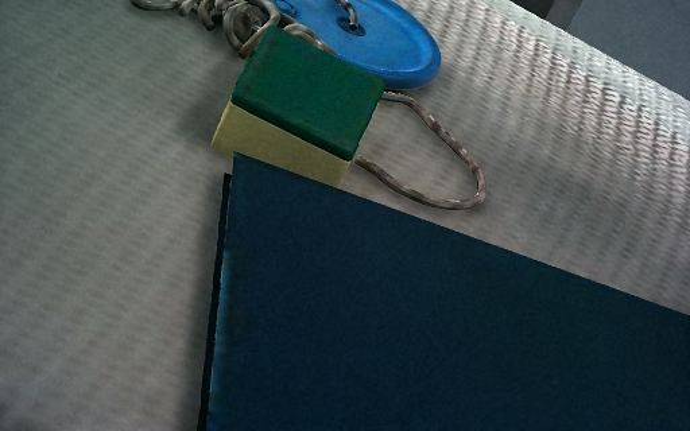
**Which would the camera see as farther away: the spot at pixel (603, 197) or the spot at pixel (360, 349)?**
the spot at pixel (603, 197)

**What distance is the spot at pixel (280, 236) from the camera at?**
31.2 inches

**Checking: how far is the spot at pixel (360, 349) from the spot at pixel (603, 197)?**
11.0 inches

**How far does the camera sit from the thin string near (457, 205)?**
35.5 inches

